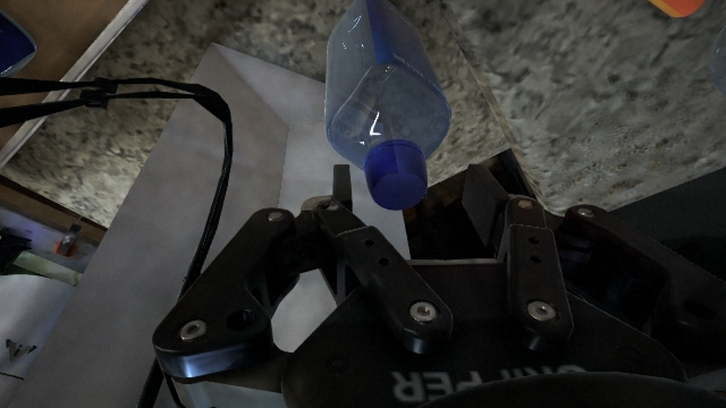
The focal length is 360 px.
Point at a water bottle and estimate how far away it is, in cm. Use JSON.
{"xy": [378, 81], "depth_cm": 17.9}
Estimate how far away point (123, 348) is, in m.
0.13
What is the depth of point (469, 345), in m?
0.08
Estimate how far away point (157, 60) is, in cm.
30.3
